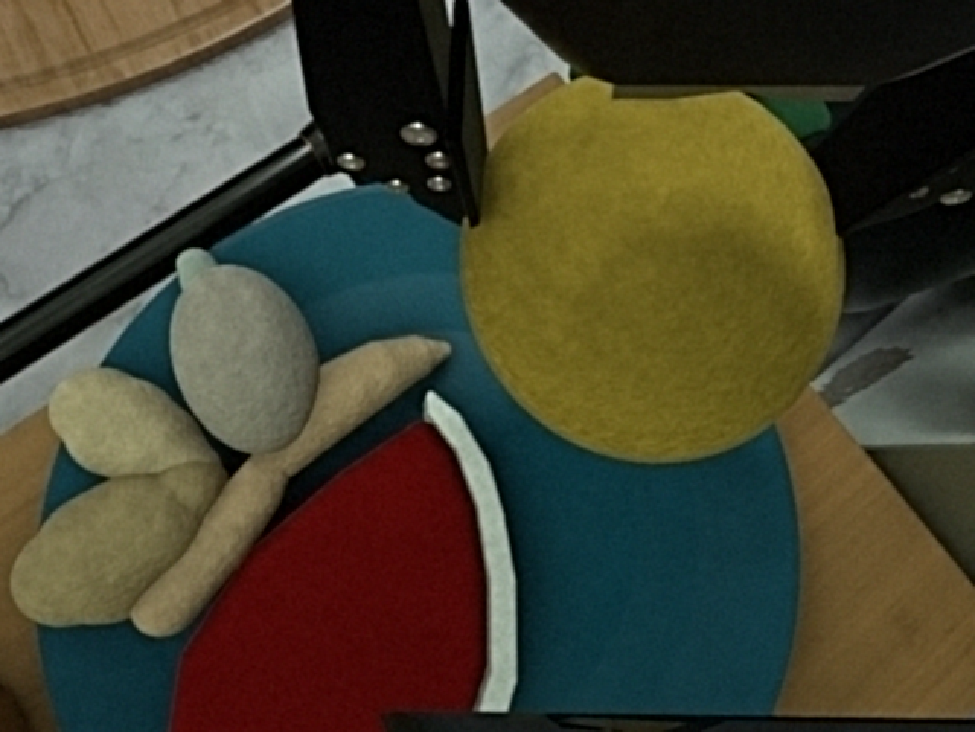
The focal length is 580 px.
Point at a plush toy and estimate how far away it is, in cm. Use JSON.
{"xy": [267, 406], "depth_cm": 16.9}
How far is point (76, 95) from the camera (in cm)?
34.8
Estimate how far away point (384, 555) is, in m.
0.181
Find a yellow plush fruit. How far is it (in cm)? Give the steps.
Position in the image: (640, 311)
Edge pixels: (460, 243), (842, 297)
Apparent size = √((842 − 460)² + (297 − 243)²) = 386 px
True size ≈ 7.9 cm
Depth = focal length × true size / apparent size = 580 × 7.9 / 386 = 11.9 cm
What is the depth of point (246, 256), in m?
0.207
